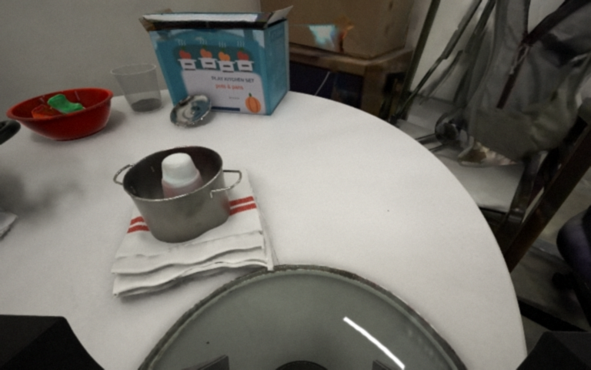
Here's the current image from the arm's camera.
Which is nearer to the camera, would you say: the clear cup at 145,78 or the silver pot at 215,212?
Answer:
silver pot
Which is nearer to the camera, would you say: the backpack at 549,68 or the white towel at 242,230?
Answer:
white towel
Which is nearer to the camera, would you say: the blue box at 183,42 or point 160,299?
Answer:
point 160,299
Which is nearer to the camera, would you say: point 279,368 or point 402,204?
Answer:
point 279,368
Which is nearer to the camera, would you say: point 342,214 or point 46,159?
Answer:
point 342,214
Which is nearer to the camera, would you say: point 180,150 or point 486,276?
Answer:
point 486,276
